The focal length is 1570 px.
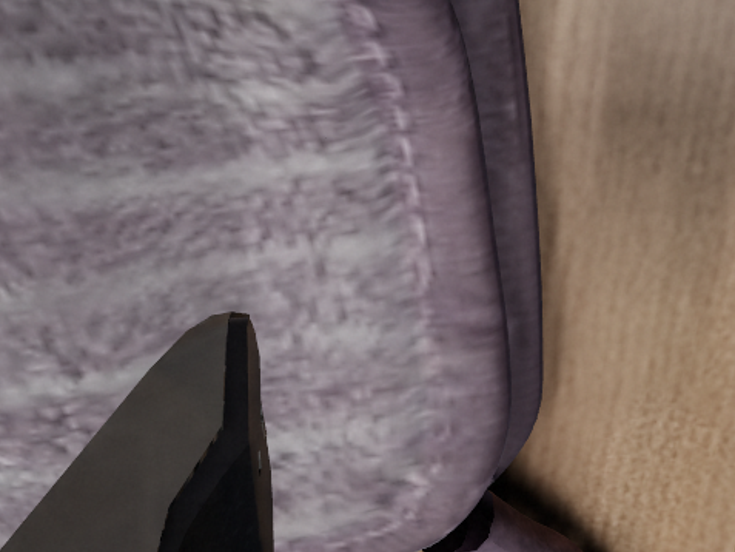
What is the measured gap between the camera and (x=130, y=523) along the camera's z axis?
105mm

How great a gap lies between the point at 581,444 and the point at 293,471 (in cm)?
3.5

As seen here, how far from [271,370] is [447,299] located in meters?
0.021

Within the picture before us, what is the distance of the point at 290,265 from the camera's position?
15.7cm

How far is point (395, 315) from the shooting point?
0.524 feet

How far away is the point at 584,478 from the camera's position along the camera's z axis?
189mm

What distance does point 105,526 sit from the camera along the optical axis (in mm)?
105

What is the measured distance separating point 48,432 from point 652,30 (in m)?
0.076

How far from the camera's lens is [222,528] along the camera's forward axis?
0.110m

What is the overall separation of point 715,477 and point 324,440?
4.9 cm

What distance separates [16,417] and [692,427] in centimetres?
7.5

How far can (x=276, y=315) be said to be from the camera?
16.1cm

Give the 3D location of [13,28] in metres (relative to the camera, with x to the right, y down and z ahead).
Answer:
(-0.030, -0.021, 0.134)

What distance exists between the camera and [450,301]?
0.158m

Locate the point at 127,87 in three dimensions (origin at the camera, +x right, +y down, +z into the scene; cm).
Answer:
(-2.1, -1.6, 13.8)

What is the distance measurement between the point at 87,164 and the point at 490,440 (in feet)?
0.176

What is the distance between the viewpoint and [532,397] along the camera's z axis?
17.4 centimetres

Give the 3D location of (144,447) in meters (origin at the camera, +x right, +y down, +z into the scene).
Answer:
(-0.015, 0.012, 0.110)
